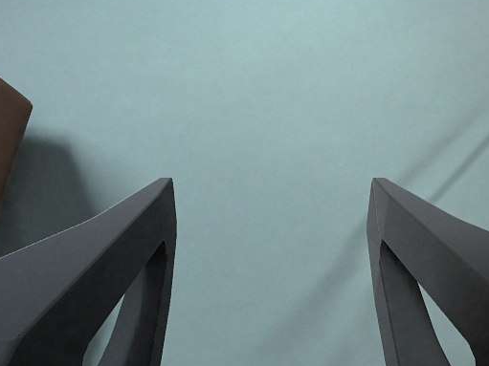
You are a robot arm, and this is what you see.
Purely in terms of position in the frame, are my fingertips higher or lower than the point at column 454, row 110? Lower
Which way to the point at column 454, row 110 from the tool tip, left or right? Right
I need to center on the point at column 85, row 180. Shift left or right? Left
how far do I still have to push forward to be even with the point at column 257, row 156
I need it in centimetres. 27 centimeters
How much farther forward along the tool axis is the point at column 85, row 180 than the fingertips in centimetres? 26 centimeters
